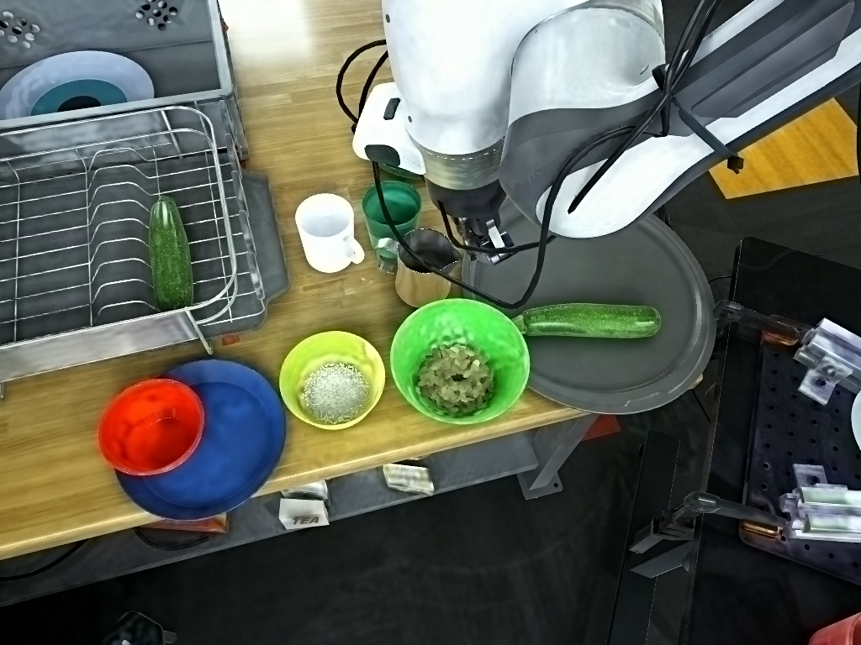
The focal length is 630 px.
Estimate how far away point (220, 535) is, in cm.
124.9
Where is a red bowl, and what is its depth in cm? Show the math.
Position in the image: (128, 426)
Opposite edges: (99, 427), (203, 427)
Span in the image = 203 - 99 = 104 px
Actual span ≈ 10.8 cm
Distance = focal length × actual span / span in the image = 630 × 10.8 / 104 = 65.4 cm
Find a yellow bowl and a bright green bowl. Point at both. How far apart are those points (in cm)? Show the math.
Yellow bowl: pixel (294, 382), depth ≈ 74.9 cm
Bright green bowl: pixel (500, 342), depth ≈ 76.4 cm
Difference in the image plane ≈ 25.0 cm
Depth difference = 76.4 - 74.9 = 1.5 cm
Straight-line distance = √(difference in the image plane² + depth difference²) = √(25.0² + 1.5²) = 25.0 cm
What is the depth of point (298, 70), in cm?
104.1
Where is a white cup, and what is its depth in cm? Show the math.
Position in the image: (337, 241)
Opposite edges: (317, 194), (340, 270)
Span in the image = √((340 - 317)² + (270 - 194)²) = 79 px
Actual span ≈ 10.3 cm
Distance = focal length × actual span / span in the image = 630 × 10.3 / 79 = 82.1 cm
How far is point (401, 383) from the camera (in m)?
0.71
